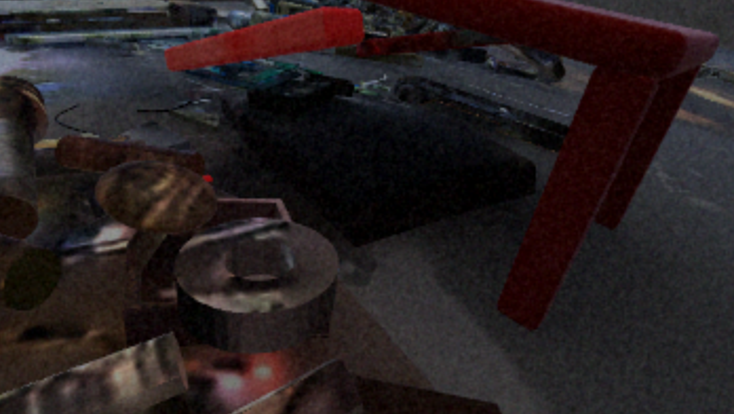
Prompt: Does the point at (260, 214) lie farther from the camera than the thick metallic ring at (279, 322)?
Response: yes

Prompt: Tell me the distance between the mottled brown knob at (186, 205) and the point at (260, 214). Tell me briefly.
Response: Best guess: 4.8 centimetres.

Prompt: Could you estimate how far the mottled brown knob at (186, 205) is from the camera? Tell me briefly.
Response: 18.1 centimetres or so.

Prompt: At what distance from the camera does the point at (148, 322) appear? Tell me briefly.
Response: Roughly 15.2 centimetres from the viewpoint.

Prompt: I need to know which is nearer the camera, the point at (74, 28) or the point at (102, 148). Tell me briefly.
Response: The point at (102, 148) is nearer the lens.

Prompt: ok so the point at (104, 153) and the point at (146, 332), which one is further away from the camera in this shot
Tell me briefly.
Response: The point at (104, 153) lies farther out.

Prompt: how far apart the thick metallic ring at (279, 322) and the point at (146, 332)
Tell me briefly.
Response: About 5.3 centimetres.

